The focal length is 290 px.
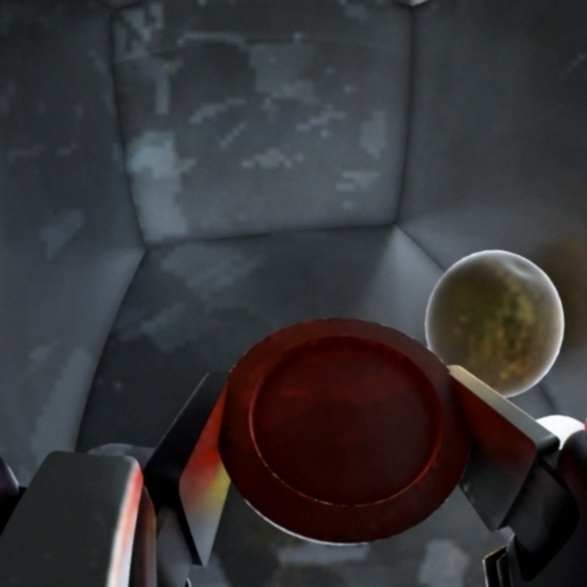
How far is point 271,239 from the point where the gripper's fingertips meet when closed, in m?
0.19

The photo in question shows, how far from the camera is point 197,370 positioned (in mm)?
133

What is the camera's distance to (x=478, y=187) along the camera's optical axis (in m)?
0.15

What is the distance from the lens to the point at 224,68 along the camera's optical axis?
160mm

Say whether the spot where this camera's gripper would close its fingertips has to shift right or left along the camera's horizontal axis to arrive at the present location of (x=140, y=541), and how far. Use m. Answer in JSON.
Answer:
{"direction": "left", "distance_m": 0.024}

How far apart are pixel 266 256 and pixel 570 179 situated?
20.3 centimetres

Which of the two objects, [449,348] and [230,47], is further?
[230,47]

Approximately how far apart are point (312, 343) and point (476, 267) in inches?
3.11

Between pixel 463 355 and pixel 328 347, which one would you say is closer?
pixel 328 347

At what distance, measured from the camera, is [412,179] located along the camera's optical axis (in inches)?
8.71

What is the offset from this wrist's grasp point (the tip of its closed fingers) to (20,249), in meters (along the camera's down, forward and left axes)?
(-0.045, 0.009, 0.120)

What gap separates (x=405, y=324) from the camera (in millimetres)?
157

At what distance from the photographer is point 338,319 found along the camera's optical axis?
7.1 centimetres

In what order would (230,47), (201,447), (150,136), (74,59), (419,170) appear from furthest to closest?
1. (419,170)
2. (150,136)
3. (230,47)
4. (74,59)
5. (201,447)

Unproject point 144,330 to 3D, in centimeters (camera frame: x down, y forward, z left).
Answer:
(2.2, 15.4, 8.9)

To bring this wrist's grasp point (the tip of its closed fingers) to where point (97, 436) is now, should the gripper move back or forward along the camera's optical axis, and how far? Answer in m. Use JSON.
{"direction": "forward", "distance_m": 0.030}

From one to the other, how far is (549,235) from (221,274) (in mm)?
204

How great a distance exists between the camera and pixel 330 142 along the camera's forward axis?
0.688ft

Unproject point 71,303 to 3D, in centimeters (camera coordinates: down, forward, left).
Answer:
(0.5, 11.5, 11.2)

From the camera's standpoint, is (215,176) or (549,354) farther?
(215,176)

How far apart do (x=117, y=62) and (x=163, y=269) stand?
0.17 metres

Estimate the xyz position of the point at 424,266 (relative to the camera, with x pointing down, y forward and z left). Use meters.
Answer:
(-0.021, 0.206, -0.102)

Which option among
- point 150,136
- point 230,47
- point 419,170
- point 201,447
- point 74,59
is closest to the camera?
point 201,447

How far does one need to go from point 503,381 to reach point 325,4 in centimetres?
26.0

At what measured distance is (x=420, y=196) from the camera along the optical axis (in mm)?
214

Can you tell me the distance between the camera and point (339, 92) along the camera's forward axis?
0.18 m

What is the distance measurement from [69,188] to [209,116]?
11.6cm
